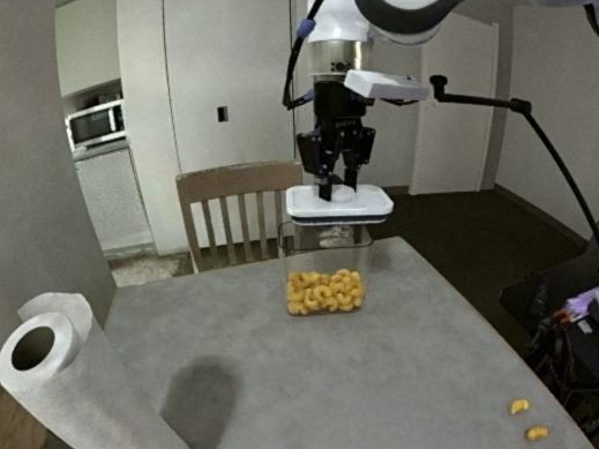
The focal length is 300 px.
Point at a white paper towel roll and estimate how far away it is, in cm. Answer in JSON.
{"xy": [76, 371], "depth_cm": 12.8}
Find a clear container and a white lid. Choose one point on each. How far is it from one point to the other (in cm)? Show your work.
Clear container: at (342, 253), depth ≈ 46.7 cm
White lid: at (366, 197), depth ≈ 44.9 cm
Gap across the image ≈ 9.4 cm
Depth gap = 46.7 - 44.9 = 1.8 cm
Distance = √(gap across the image² + depth gap²) = √(9.4² + 1.8²) = 9.6 cm
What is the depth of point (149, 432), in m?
0.195
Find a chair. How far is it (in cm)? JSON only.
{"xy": [222, 177], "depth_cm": 93.0}
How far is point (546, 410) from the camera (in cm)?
31.9
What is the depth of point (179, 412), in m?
0.368
